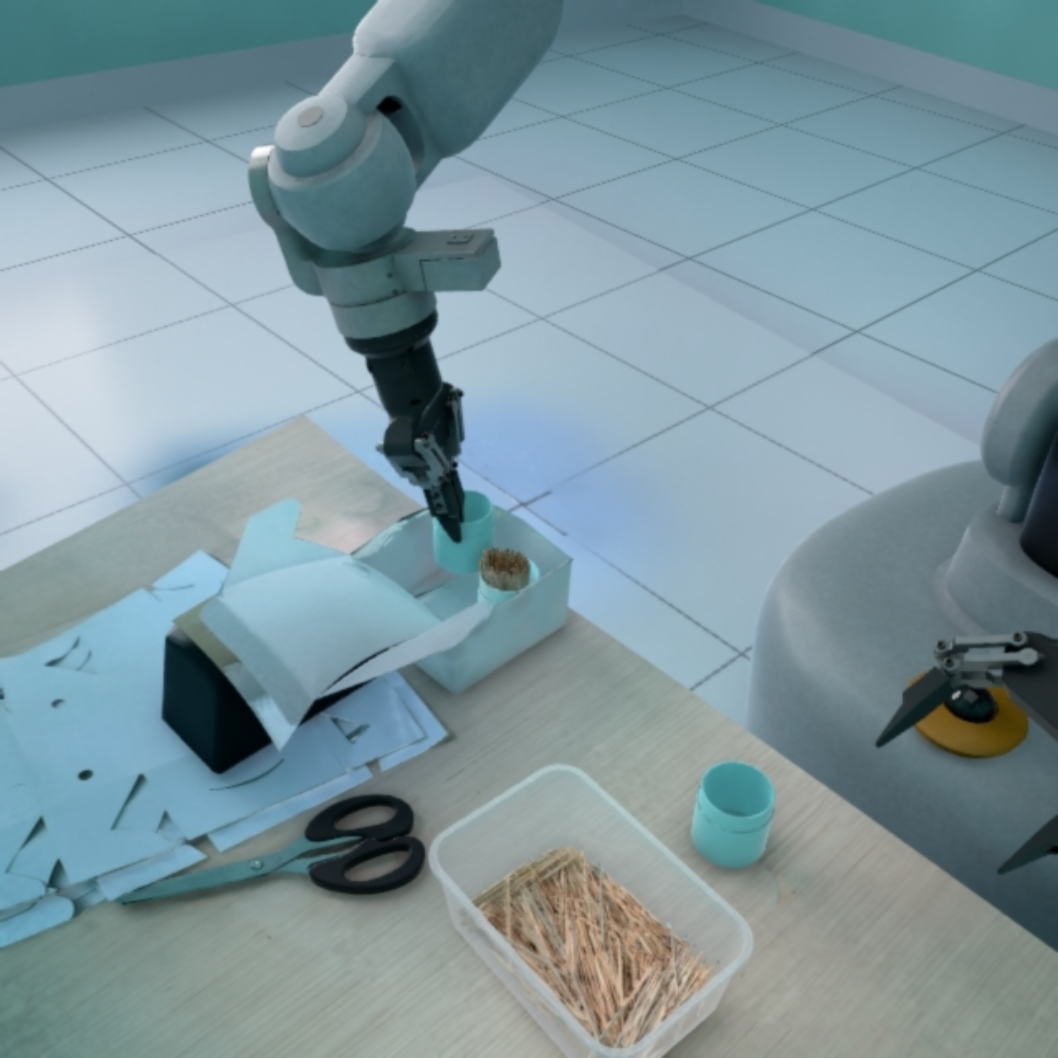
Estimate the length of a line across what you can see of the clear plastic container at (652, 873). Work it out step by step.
Real size: about 17.8 cm
Edges: (492, 800), (691, 1029)
Size in pixels = sqrt((691 - 492)^2 + (1029 - 800)^2) = 303 px
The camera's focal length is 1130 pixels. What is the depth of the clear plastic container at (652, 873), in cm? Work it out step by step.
Depth = focal length * real size / size in pixels = 1130 * 17.8 / 303 = 66.4 cm
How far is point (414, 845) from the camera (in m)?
0.765
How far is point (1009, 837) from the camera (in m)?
0.853
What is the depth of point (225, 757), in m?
0.808
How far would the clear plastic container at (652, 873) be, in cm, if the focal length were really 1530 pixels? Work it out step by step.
Depth = focal length * real size / size in pixels = 1530 * 17.8 / 303 = 89.9 cm
